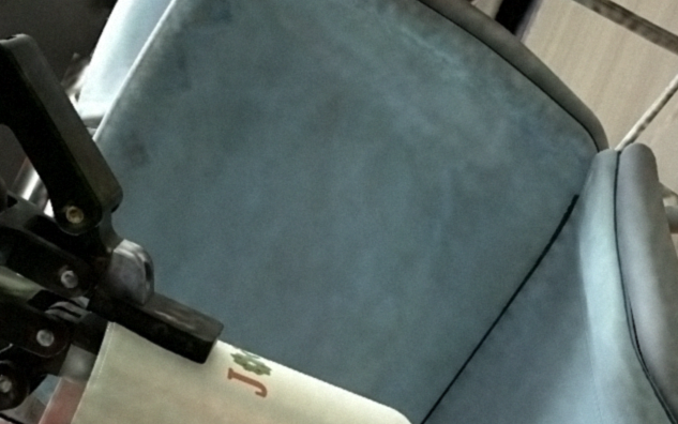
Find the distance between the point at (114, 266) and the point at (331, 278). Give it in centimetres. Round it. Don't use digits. seventy-one centimetres
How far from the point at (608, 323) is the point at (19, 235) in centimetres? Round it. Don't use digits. forty-three centimetres
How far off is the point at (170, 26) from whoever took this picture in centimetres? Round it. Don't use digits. one hundred thirteen centimetres
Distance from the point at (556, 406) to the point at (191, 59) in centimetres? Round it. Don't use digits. thirty-nine centimetres
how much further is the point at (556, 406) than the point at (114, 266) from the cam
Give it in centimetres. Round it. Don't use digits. forty-seven centimetres
